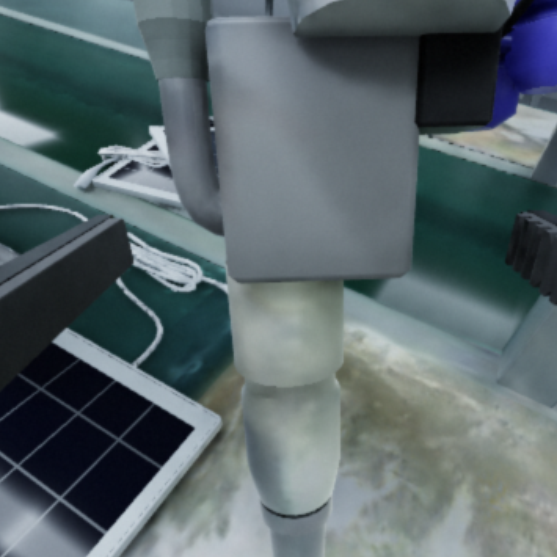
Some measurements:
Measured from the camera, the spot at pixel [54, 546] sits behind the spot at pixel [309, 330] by 66 millimetres.
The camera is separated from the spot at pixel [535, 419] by 232 millimetres.
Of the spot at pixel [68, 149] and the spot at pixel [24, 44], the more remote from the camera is the spot at pixel [24, 44].
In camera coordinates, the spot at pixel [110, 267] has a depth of 89 millimetres.
